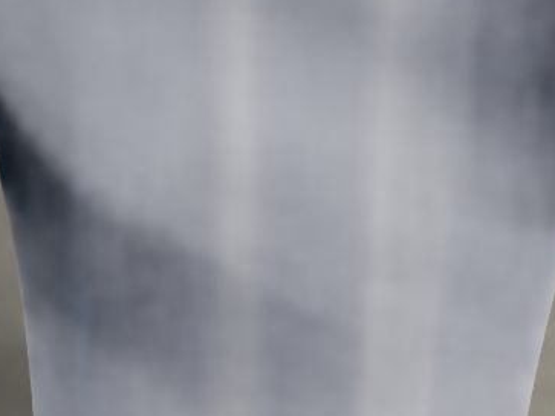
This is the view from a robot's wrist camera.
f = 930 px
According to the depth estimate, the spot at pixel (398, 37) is 3 in from the camera.
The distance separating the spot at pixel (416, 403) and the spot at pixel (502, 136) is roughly 1 in.
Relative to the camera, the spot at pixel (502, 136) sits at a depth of 3 in.
